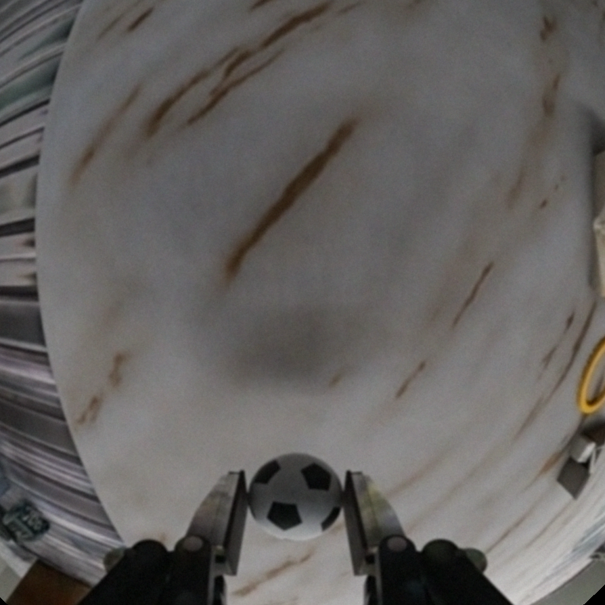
distance the small grey bracket @ <570, 478> to the surface at <447, 78> - 0.311 m.
farther from camera (the surface at <447, 78> vs the small grey bracket @ <570, 478>) - The small grey bracket @ <570, 478>.
nearer the camera, the surface at <550, 391> or the surface at <432, 74> - The surface at <432, 74>.
the surface at <434, 28> z-depth - 0.099 m.
the surface at <459, 225> depth (from camera) - 0.121 m.
